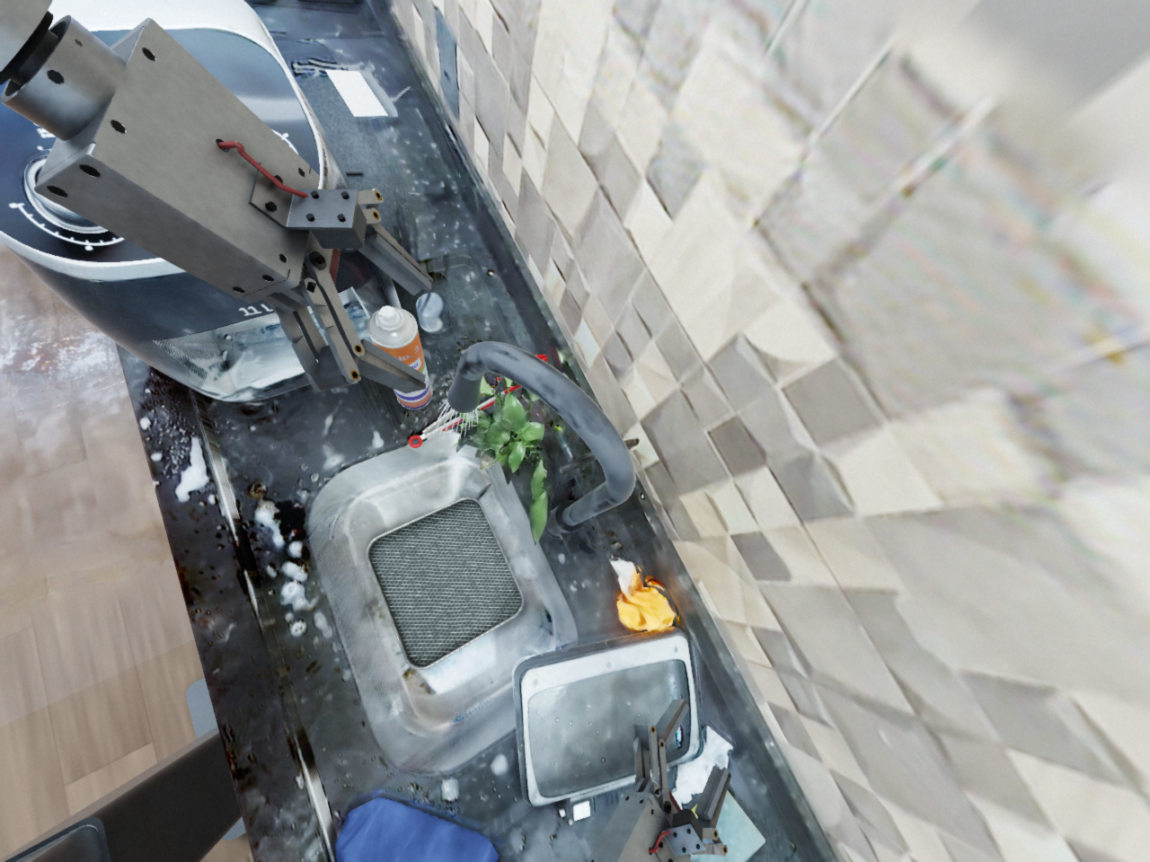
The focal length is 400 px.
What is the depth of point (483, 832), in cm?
52.3
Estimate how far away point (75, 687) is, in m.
1.127
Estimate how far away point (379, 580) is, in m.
0.743
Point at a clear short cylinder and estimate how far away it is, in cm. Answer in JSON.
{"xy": [440, 321], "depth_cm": 70.6}
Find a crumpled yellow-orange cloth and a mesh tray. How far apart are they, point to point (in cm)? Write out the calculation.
Crumpled yellow-orange cloth: pixel (637, 602), depth ≈ 61.8 cm
Mesh tray: pixel (418, 584), depth ≈ 75.8 cm
Gap across the image ≈ 39.1 cm
Depth gap = 75.8 - 61.8 = 14.0 cm
Distance = √(gap across the image² + depth gap²) = √(39.1² + 14.0²) = 41.5 cm
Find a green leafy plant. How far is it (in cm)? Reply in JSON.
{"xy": [514, 444], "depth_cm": 56.2}
